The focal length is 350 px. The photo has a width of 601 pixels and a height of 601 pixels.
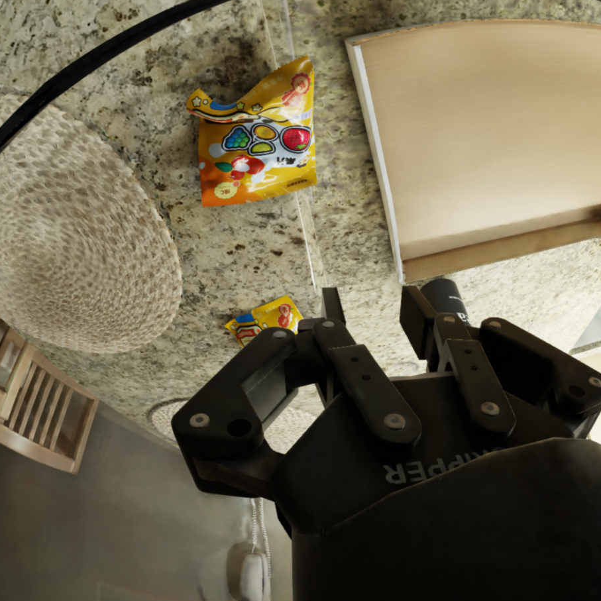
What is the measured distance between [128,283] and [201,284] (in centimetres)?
8.2

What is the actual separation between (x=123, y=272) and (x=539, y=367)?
14.00 inches

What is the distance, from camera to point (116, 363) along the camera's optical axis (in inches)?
18.98

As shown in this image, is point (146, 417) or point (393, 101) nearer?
point (393, 101)

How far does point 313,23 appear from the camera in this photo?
248 mm

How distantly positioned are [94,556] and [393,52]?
147.2 centimetres

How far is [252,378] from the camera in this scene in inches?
4.03

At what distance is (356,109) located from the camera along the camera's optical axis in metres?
0.318

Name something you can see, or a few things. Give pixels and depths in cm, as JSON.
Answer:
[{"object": "phone handset", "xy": [250, 599], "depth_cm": 63.2}, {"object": "yellow-orange sachet", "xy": [251, 128], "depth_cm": 21.6}]

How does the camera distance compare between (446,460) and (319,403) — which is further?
(319,403)

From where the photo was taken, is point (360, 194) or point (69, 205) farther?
point (360, 194)

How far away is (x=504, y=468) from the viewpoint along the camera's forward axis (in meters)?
0.038

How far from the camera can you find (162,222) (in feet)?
0.924

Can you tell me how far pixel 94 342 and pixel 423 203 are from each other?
487 millimetres

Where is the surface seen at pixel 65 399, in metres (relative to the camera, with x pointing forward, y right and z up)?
(1.025, -0.859, -0.362)

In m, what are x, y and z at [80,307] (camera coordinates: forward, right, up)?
(0.368, -0.273, -0.009)

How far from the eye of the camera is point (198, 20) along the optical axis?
6.34 inches

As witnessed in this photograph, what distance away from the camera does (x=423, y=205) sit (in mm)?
411
